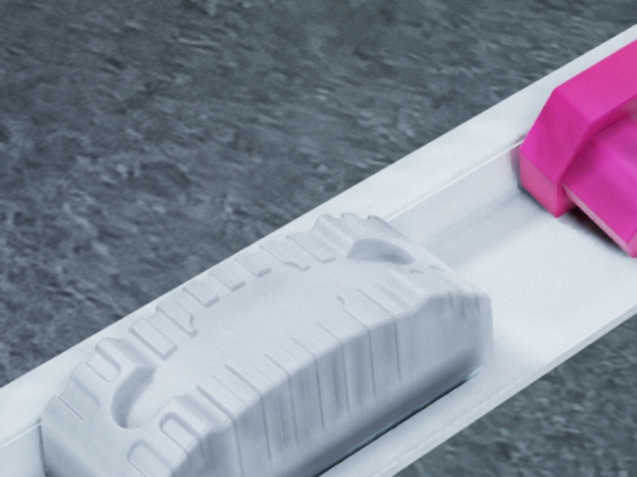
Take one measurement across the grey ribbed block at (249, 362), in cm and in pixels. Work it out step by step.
Real size: about 7.2 cm
Opposite edges: (197, 280), (321, 474)
Apparent size = sqrt((321 - 197)^2 + (474 - 280)^2) = 230 px
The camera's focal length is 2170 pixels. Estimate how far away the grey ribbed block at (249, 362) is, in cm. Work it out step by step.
Depth = focal length * real size / apparent size = 2170 * 7.2 / 230 = 67.9 cm
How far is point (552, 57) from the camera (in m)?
1.995
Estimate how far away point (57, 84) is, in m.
1.991
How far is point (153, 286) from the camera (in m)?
1.766
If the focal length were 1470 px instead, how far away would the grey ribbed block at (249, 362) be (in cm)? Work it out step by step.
Depth = focal length * real size / apparent size = 1470 * 7.2 / 230 = 46.0 cm
